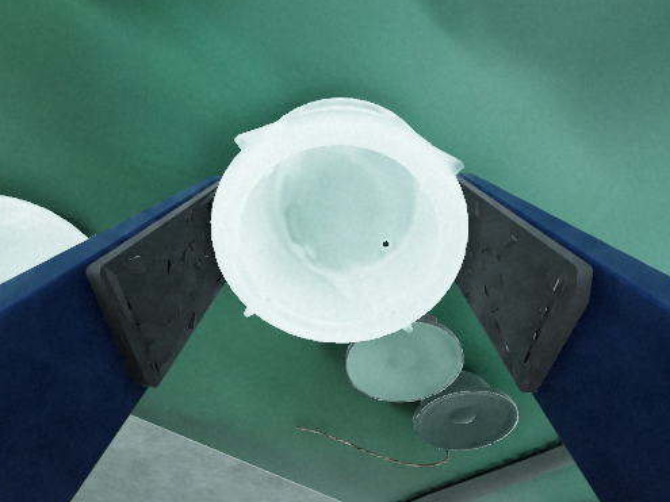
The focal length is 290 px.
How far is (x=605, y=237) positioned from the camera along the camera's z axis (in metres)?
0.117

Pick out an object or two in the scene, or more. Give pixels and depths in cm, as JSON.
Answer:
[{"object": "white plastic cup", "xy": [367, 223], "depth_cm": 10.2}, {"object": "dark disc", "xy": [466, 406], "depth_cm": 14.4}, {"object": "black shoulder bag", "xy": [555, 456], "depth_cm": 18.5}]

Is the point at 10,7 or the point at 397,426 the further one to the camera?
the point at 397,426

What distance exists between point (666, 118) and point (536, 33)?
5.5 cm

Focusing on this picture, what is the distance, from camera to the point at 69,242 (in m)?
0.110

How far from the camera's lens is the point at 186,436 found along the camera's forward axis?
0.192 meters

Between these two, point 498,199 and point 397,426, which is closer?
point 498,199

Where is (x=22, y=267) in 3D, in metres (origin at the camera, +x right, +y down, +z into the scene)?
(-0.102, 0.005, 0.094)

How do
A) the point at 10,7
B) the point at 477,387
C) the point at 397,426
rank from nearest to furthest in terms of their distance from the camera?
1. the point at 10,7
2. the point at 477,387
3. the point at 397,426

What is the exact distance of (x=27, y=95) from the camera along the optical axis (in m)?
0.097

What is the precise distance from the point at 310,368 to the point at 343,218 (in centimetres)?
9.6

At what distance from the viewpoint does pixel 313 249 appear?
0.353 ft

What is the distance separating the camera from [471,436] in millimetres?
153

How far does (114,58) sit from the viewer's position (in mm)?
92

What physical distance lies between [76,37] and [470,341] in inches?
7.66

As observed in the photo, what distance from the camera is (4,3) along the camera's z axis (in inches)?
3.38

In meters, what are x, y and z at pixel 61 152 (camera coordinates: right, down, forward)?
(-0.100, -0.036, 0.106)

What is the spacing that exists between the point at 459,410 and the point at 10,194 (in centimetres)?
22.0
